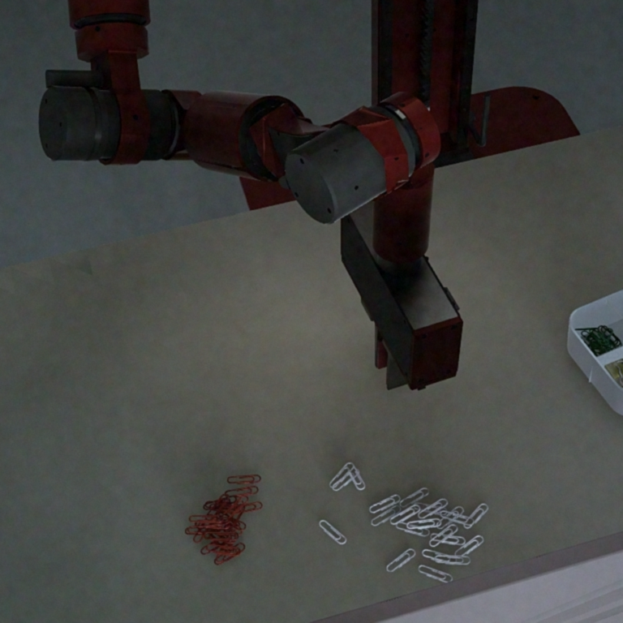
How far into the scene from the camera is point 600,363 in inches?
43.71

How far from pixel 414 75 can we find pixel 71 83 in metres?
0.783

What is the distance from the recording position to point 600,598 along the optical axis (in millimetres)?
725

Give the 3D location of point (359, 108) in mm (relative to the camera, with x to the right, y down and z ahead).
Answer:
(35, -148, 902)

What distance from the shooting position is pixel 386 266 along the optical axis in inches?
39.98

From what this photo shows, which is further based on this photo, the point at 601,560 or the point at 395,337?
the point at 395,337

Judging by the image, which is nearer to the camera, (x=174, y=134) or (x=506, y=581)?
(x=506, y=581)

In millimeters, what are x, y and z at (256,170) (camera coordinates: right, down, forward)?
(-45, -116, 1022)

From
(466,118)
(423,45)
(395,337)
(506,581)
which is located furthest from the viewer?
(466,118)

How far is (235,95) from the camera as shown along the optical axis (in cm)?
104.3

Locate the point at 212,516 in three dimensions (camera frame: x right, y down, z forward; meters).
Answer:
(-0.084, 0.174, 1.054)

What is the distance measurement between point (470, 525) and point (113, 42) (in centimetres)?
52.5

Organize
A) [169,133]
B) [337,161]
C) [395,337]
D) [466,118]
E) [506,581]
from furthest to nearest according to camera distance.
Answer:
[466,118]
[169,133]
[395,337]
[337,161]
[506,581]

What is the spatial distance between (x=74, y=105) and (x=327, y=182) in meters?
0.316

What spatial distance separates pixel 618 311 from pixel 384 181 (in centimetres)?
39.3

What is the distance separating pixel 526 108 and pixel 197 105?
3.400 feet

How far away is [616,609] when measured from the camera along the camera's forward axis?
2.442 feet

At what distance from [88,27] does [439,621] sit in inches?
25.67

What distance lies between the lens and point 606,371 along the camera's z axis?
110.4 centimetres

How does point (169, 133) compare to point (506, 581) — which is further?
point (169, 133)

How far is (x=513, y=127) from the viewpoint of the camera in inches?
77.38

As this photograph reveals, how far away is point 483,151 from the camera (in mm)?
1933

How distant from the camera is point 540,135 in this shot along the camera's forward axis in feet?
6.405
